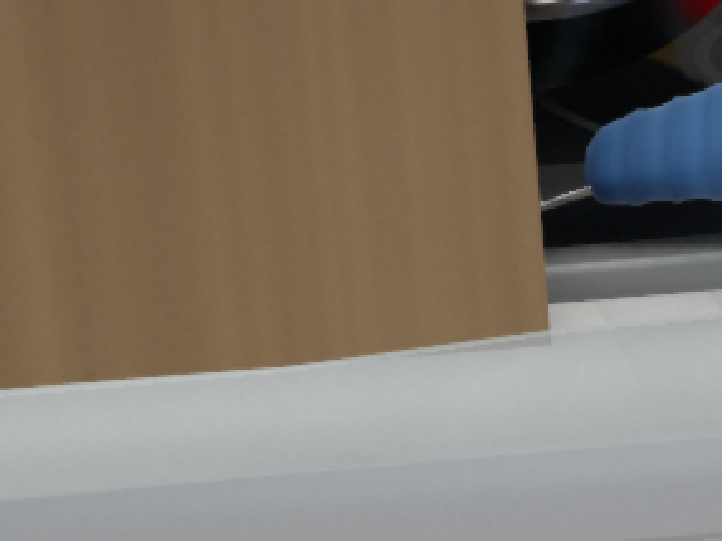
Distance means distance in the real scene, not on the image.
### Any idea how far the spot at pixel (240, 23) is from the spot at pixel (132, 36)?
Around 0.012 metres

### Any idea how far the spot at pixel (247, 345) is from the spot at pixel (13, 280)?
Around 0.027 metres

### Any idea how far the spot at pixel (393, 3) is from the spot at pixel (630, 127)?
Around 0.041 metres

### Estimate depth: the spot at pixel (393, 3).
Around 0.466 metres

